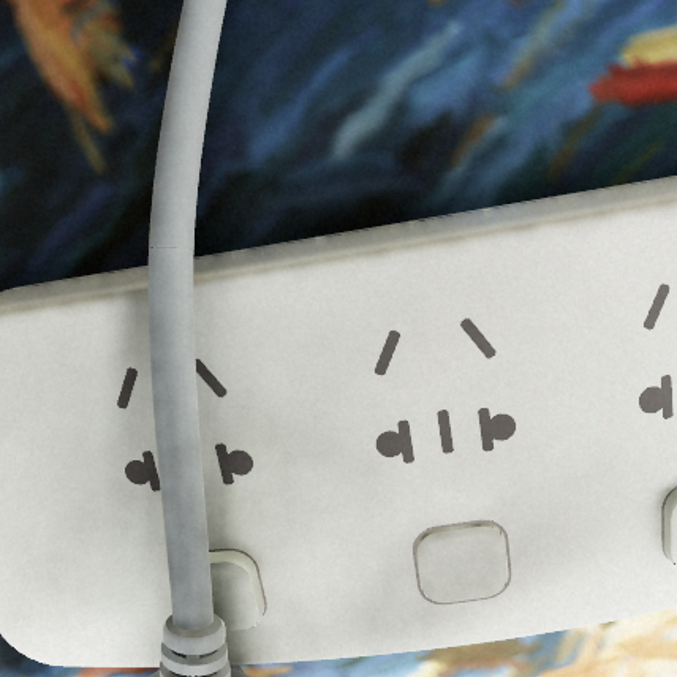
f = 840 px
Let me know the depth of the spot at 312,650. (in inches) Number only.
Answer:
5.6
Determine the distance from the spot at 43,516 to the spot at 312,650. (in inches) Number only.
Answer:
2.1
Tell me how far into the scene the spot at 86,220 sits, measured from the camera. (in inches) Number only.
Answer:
6.0
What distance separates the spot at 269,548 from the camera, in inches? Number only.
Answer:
5.4
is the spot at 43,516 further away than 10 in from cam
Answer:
No
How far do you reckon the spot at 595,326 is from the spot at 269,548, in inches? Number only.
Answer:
2.5
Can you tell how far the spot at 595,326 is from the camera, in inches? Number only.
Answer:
4.8
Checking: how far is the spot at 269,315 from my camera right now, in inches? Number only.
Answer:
5.0
